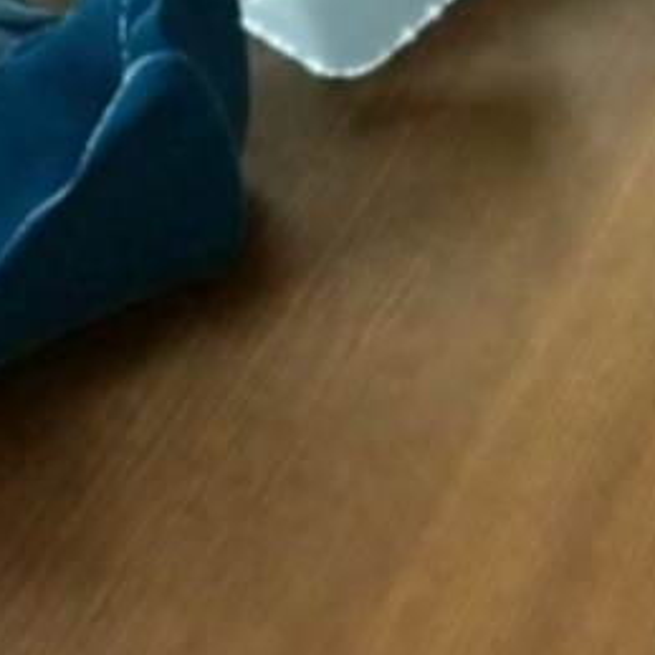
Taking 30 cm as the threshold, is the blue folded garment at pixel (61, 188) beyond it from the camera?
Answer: Yes.
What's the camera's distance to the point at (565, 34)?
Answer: 48.7 cm.
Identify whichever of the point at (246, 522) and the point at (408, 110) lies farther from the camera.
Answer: The point at (408, 110).
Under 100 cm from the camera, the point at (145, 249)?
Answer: Yes.
